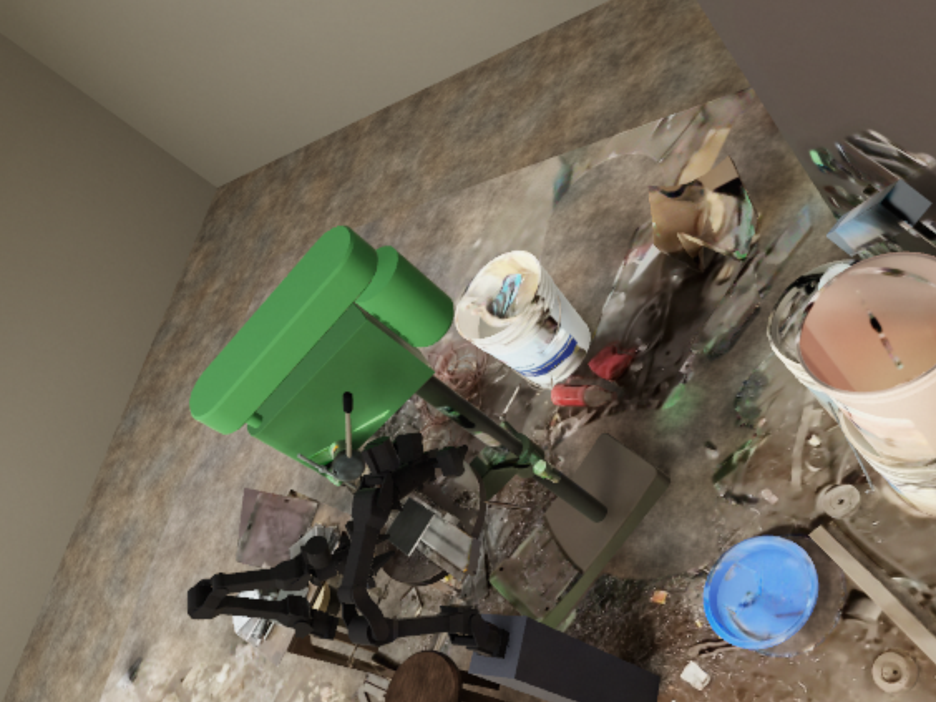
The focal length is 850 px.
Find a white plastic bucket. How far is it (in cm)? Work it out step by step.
Location: (543, 319)
Opposite edges: (476, 274), (573, 371)
Apparent span = √((573 − 476)² + (371 − 274)²) = 137 px
Actual span ≈ 47.5 cm
Distance from the camera = focal length × actual span / apparent span = 850 × 47.5 / 137 = 294.7 cm
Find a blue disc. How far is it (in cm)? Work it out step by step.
Location: (742, 586)
Opposite edges: (703, 592), (818, 592)
Apparent span = 818 − 703 = 115 px
Actual span ≈ 29.3 cm
Distance from the camera = focal length × actual span / apparent span = 850 × 29.3 / 115 = 216.6 cm
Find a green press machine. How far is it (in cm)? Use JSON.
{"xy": [389, 307], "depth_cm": 179.2}
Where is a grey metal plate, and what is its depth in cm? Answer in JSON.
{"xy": [417, 516], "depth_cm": 219.1}
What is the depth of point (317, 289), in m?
1.695
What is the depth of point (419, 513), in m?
2.193
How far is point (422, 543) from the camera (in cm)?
220.0
